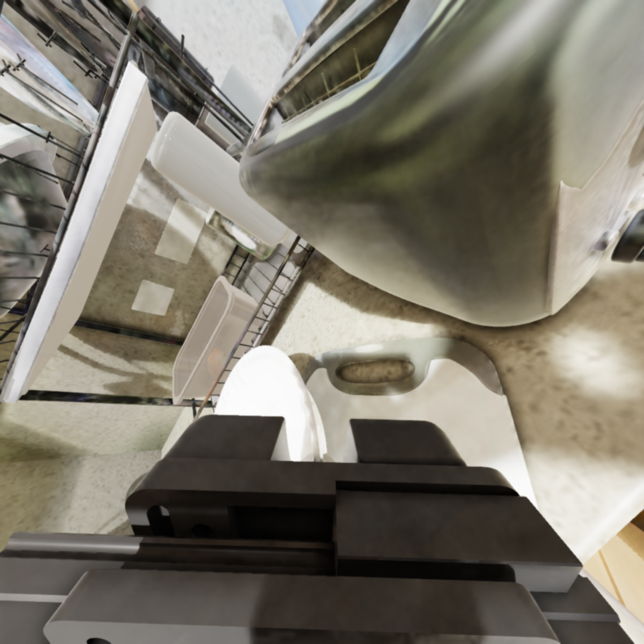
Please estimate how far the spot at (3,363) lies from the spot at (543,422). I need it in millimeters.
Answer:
791 millimetres.
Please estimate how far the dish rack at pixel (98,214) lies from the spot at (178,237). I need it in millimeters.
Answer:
241 millimetres.
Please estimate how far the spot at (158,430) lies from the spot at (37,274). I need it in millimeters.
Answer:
570 millimetres.
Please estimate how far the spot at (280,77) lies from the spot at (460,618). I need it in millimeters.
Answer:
268 millimetres.
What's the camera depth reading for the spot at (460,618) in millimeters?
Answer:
21 millimetres.
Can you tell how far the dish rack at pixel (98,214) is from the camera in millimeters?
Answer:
224 millimetres.
